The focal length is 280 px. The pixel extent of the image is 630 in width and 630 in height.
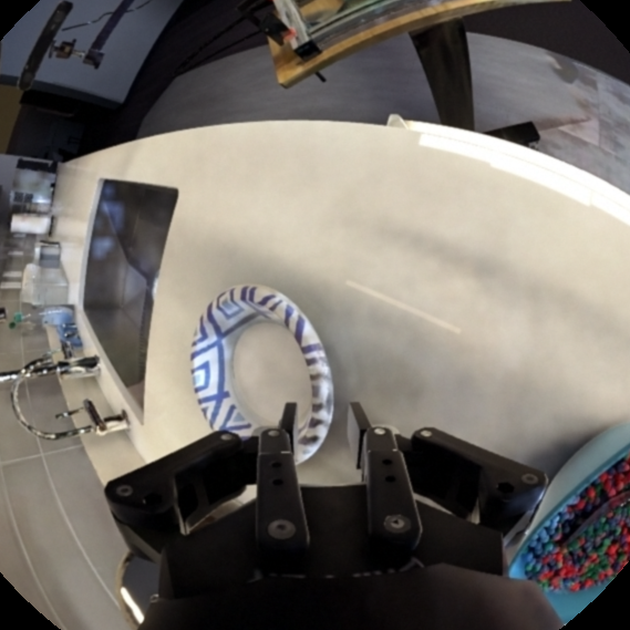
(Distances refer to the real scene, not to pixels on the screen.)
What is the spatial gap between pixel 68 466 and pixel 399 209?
657mm

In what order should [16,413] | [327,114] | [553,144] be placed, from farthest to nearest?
[327,114] > [553,144] > [16,413]

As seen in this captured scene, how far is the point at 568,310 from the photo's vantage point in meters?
0.124

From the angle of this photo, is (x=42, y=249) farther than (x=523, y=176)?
Yes

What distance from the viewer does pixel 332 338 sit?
0.211m

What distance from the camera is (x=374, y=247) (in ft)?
0.624

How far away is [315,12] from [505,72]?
982 mm

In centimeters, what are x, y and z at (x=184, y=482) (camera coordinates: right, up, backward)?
(-4.2, -5.5, -7.3)

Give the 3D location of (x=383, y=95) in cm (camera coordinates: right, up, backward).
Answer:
(31.9, 99.2, -98.0)

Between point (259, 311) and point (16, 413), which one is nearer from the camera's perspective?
point (259, 311)

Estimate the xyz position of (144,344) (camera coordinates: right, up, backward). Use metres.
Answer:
(-0.462, -0.084, -0.665)

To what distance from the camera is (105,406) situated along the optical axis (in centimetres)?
50.6

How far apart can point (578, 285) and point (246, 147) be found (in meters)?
0.311

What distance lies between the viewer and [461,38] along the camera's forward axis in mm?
271

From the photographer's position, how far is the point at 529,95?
650 millimetres

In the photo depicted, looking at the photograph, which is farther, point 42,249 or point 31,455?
point 42,249

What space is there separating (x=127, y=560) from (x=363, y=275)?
333 mm

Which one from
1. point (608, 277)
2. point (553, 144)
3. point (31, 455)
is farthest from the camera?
point (553, 144)

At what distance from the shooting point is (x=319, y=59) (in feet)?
1.121

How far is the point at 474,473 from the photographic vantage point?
0.073 metres

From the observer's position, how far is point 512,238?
0.142 m

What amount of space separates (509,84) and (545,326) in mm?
1294

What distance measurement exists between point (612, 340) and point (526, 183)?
117 millimetres
